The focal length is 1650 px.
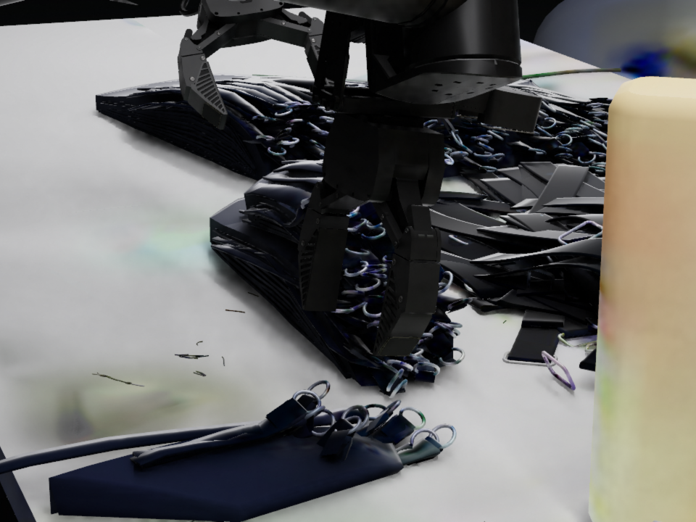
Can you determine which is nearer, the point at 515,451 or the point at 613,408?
the point at 613,408

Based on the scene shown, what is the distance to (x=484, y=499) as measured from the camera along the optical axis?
1.167 meters

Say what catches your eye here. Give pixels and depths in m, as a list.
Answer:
- black strap (531, 341): 1.455 m

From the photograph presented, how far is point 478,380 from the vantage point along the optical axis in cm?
137.7

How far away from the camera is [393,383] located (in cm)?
133.0

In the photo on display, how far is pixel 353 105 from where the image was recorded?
1.150 meters

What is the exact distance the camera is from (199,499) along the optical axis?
3.707 feet

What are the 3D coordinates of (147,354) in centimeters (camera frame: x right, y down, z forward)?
(-17.4, 8.1, 143.5)

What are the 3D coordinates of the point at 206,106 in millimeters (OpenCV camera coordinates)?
(-137, -151, 1610)

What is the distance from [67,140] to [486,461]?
3.602 feet

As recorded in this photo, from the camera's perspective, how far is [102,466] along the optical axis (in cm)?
114.7

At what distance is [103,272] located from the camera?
1648mm

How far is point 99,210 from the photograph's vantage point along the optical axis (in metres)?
1.858

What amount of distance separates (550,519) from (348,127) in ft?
1.014

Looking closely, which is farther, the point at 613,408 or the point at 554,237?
the point at 554,237

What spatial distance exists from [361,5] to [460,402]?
43.3cm

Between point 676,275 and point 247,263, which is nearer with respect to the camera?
point 676,275

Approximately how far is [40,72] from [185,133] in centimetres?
57.2
